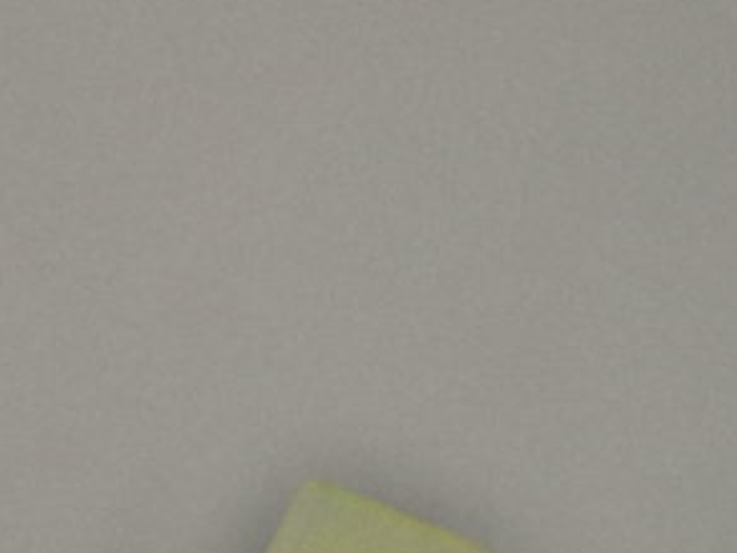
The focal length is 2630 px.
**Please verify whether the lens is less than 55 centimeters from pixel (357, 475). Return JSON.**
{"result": true}

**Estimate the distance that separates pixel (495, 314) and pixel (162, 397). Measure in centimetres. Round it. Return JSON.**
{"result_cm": 4}

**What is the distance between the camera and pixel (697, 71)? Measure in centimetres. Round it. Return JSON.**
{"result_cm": 29}

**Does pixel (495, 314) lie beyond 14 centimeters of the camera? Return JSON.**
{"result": true}

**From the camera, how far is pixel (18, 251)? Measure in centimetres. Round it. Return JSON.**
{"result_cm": 28}

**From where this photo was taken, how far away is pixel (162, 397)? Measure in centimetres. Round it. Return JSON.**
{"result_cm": 27}

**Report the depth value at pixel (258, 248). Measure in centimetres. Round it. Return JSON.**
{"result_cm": 28}

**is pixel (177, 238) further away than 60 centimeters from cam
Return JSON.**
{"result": false}

